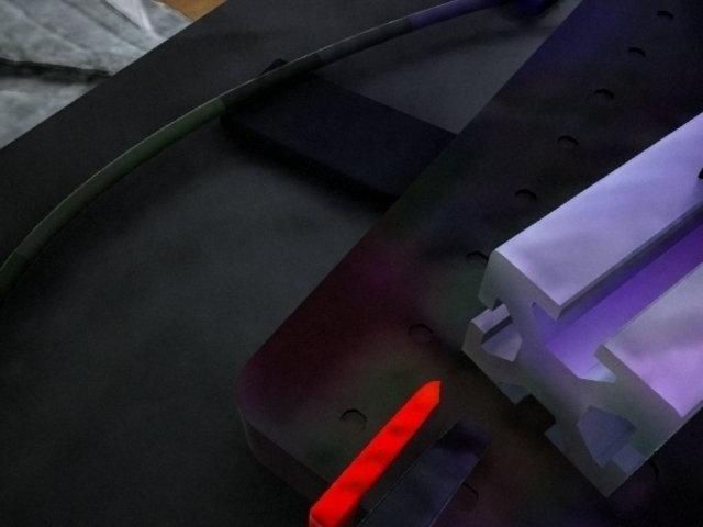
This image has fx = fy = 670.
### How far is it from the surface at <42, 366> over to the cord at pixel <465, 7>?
around 18.2cm

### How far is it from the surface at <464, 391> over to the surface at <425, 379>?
around 0.8cm

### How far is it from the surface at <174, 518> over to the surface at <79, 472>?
around 2.5cm

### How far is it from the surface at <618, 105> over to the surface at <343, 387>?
around 12.0cm

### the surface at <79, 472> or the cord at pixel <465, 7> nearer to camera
the surface at <79, 472>

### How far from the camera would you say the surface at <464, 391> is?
around 14.0cm

